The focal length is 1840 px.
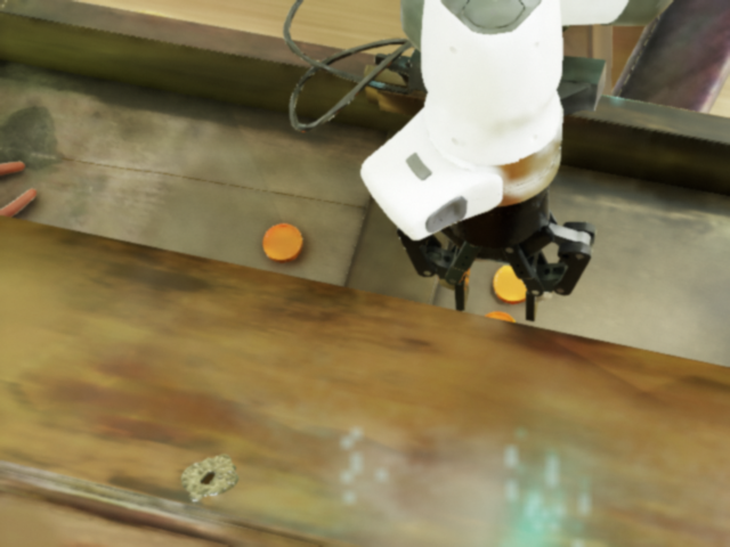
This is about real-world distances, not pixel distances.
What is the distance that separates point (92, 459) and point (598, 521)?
287 mm

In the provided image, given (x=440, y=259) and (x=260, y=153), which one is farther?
(x=260, y=153)

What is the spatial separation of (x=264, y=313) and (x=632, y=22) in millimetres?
312

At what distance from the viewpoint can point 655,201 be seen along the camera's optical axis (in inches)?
56.62

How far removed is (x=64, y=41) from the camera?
58.76 inches

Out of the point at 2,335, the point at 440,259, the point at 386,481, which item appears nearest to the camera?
the point at 386,481

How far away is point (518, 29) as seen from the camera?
3.532 feet

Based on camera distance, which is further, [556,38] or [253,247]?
[253,247]

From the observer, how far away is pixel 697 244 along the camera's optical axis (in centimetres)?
142.0

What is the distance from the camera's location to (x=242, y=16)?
2357 mm

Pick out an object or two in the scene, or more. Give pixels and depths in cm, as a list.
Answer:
- red pliers (18, 205): 148.7 cm
- orange disc (285, 235): 145.4 cm

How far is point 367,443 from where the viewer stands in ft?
3.569

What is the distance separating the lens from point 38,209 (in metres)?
1.495

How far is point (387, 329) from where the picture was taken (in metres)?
1.238

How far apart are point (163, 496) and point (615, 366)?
1.168ft

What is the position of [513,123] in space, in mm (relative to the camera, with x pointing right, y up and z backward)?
(92, 93, -1137)

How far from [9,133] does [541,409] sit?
1.926 ft

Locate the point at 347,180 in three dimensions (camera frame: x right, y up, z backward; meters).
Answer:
(-0.014, 0.075, -1.475)
